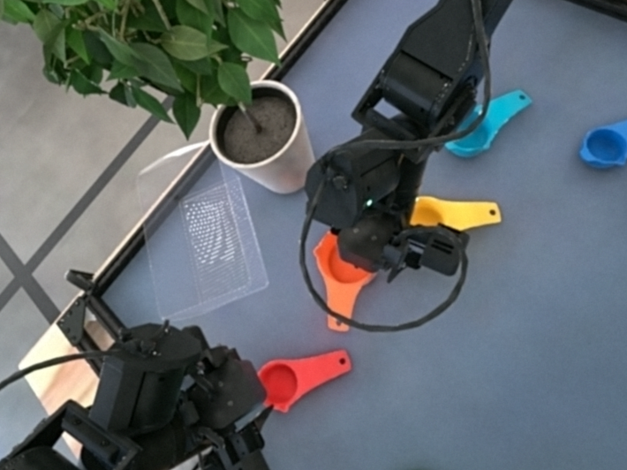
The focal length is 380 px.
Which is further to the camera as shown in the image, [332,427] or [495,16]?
[332,427]

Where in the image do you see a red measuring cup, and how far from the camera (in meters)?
(320, 370), 0.512 meters

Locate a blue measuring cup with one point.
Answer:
[608,150]

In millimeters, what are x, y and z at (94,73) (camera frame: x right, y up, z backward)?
(-175, 129, -306)

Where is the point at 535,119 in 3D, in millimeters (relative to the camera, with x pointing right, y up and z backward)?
(324, 168, -544)

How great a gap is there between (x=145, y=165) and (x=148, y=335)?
171.1 cm

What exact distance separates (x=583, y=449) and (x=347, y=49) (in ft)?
2.189

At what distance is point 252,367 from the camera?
1.239ft

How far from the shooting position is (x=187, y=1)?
239 mm

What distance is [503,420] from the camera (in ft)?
1.503

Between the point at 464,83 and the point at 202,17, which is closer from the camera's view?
the point at 202,17

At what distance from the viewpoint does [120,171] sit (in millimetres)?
1862

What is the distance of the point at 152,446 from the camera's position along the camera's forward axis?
1.018 ft

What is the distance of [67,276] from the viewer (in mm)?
639

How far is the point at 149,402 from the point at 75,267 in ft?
5.861

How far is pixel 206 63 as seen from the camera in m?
0.271

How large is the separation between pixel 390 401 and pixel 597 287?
299 millimetres

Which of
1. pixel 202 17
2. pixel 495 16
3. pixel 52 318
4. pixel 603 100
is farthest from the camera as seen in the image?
pixel 52 318

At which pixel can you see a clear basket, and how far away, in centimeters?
[180, 203], 66.4 centimeters

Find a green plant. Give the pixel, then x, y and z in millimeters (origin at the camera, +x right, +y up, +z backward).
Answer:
[268, 155], at (-60, 106, -510)

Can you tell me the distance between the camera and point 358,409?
0.506 m
